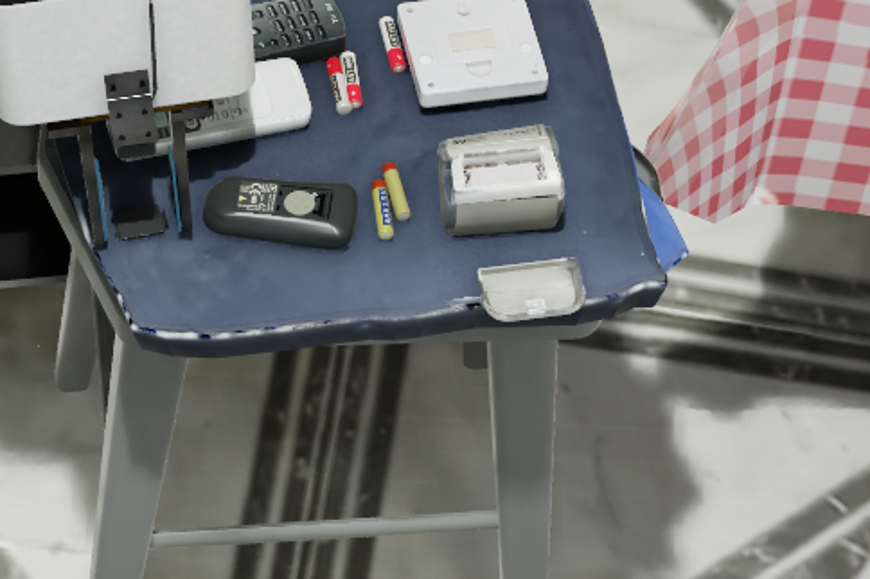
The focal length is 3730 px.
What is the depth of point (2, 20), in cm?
223.4
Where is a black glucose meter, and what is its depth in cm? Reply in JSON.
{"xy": [331, 216], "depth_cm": 235.7}
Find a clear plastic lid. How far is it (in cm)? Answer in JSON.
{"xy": [502, 283], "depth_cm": 234.5}
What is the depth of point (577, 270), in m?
2.345
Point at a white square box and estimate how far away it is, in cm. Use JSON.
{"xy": [441, 36], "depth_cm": 244.4}
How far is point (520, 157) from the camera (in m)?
2.346
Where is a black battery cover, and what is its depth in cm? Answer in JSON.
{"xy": [137, 218], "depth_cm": 237.5}
